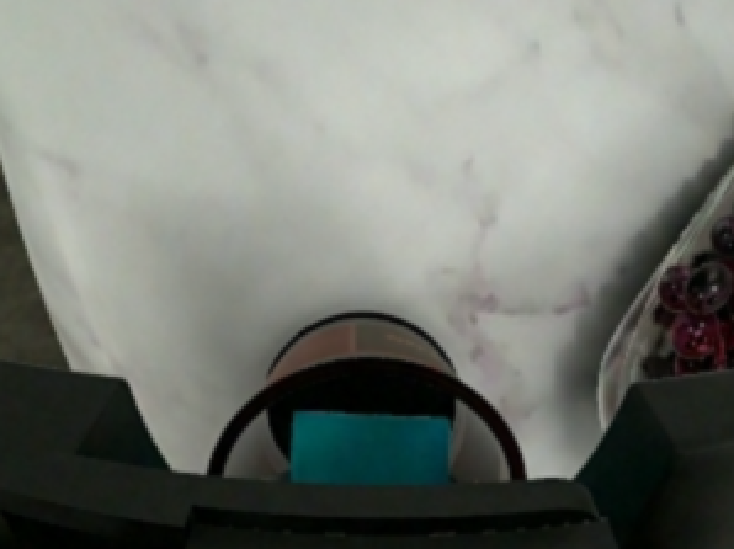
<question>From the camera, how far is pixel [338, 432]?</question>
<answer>14.1 centimetres</answer>
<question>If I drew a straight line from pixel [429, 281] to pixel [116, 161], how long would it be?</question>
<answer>14.7 centimetres</answer>
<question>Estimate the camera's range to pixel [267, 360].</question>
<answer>24.6 centimetres</answer>
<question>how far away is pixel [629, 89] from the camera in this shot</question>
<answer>23.7 centimetres</answer>
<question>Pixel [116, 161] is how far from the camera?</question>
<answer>23.6 centimetres</answer>
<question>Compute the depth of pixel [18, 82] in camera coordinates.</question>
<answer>23.1 centimetres</answer>
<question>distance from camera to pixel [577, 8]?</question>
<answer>23.3 centimetres</answer>
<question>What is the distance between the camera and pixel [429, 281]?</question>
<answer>24.4 centimetres</answer>
